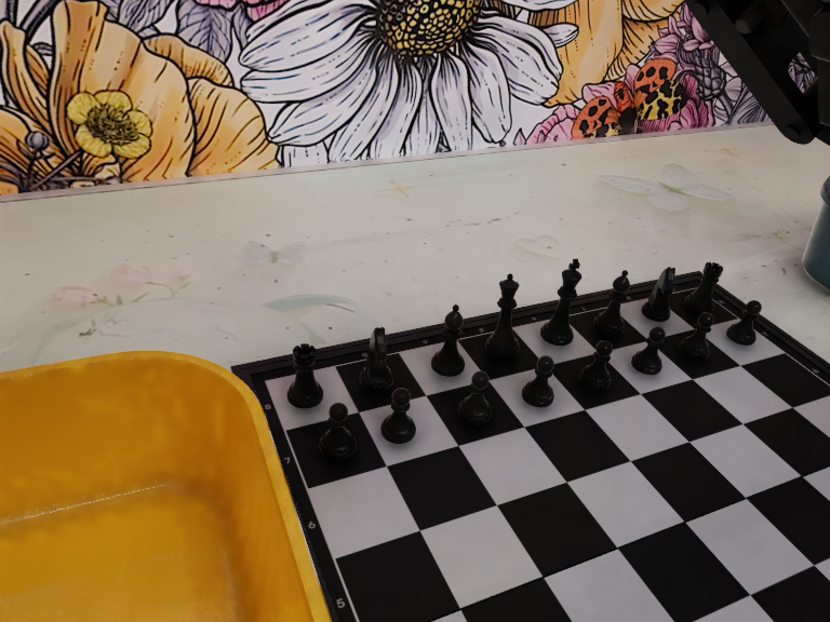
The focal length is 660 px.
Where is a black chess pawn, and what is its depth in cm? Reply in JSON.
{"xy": [596, 370], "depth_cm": 33.8}
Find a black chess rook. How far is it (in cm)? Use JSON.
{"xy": [305, 364], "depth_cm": 30.1}
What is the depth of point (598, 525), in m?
0.272
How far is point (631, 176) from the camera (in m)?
0.622
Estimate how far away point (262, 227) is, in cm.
48.7
